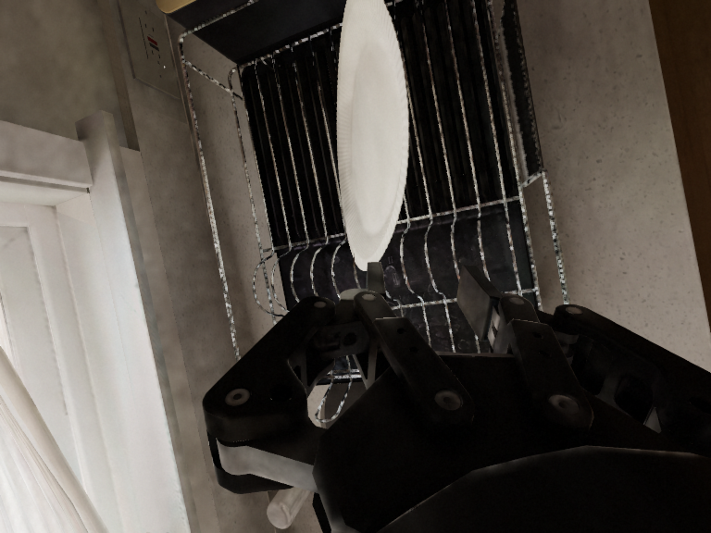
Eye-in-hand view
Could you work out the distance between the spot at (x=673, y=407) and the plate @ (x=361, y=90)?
It comes to 12.0in.
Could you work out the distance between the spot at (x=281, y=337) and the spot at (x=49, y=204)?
It comes to 18.8in.
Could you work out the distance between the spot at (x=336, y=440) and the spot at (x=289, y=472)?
It comes to 0.6in.
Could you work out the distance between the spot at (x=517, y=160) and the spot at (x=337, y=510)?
It comes to 13.7in.
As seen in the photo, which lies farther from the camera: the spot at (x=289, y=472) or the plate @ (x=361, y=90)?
It's the plate @ (x=361, y=90).
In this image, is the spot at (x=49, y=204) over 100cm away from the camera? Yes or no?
No.
